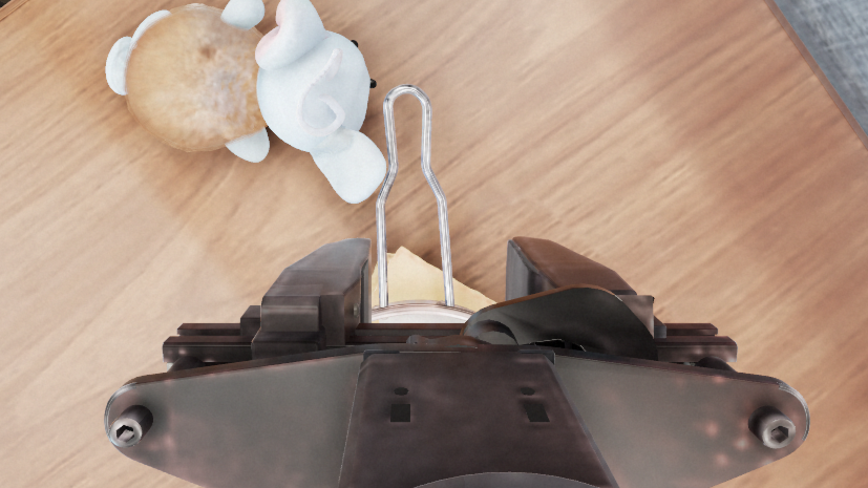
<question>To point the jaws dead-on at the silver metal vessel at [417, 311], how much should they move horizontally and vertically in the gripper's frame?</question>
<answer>5 mm left, 16 mm down.</answer>
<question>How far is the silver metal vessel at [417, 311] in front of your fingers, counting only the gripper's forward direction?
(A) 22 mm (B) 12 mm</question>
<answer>A</answer>
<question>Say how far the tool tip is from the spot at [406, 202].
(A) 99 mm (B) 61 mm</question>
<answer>B</answer>
